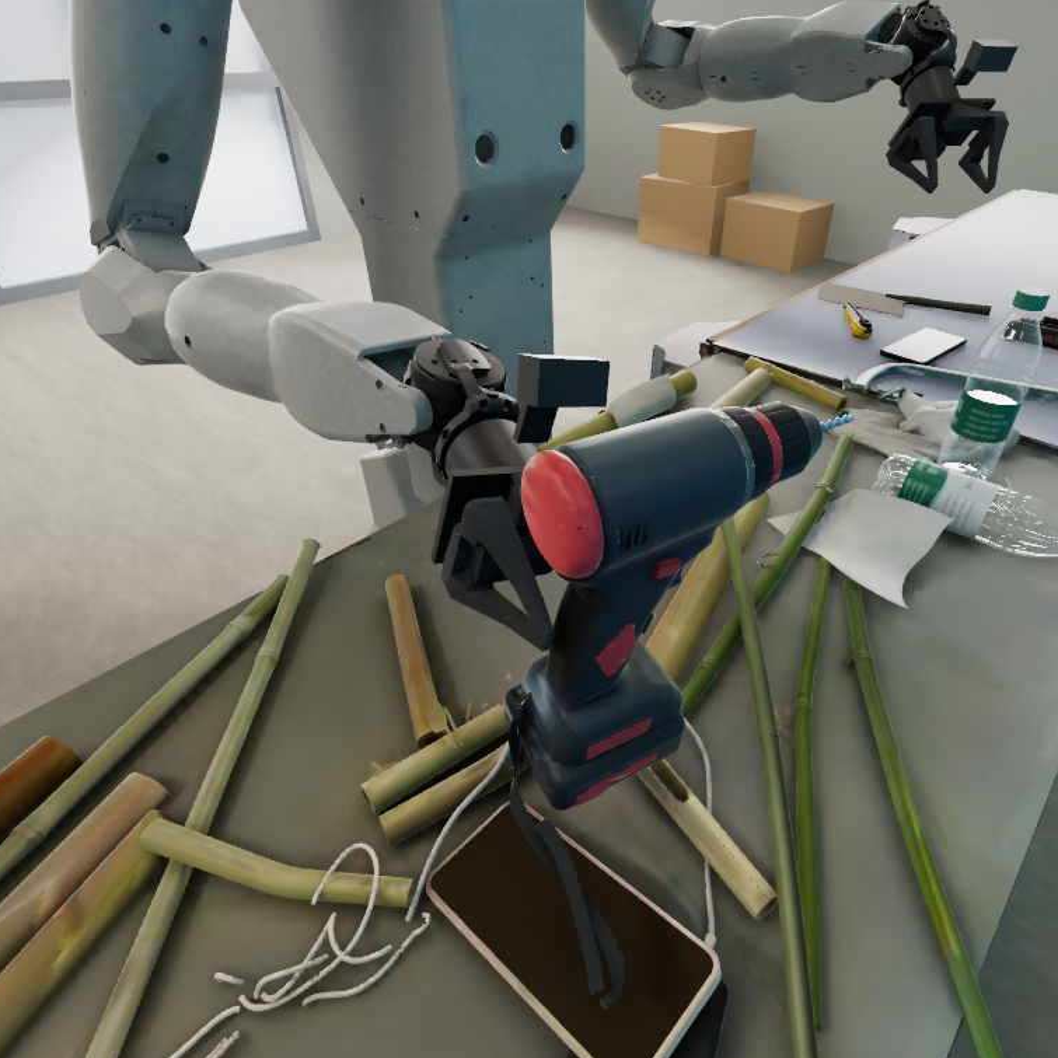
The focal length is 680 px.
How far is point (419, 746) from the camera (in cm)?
50.0
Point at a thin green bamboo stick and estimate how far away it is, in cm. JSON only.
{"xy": [774, 765], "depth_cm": 46.1}
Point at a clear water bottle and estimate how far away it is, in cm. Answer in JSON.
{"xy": [1022, 344], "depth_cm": 69.8}
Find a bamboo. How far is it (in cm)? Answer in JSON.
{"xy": [46, 967], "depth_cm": 37.8}
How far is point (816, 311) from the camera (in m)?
1.255
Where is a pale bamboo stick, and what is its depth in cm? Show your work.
Position in the image: (258, 876)
Endpoints: (141, 832), (318, 888)
Size in the image = sqrt((318 - 141)**2 + (888 - 832)**2) = 186 px
Real size ~ 11.8 cm
Distance from the camera = focal length * real size / size in the image = 680 * 11.8 / 186 = 43.1 cm
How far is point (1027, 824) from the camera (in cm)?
44.7
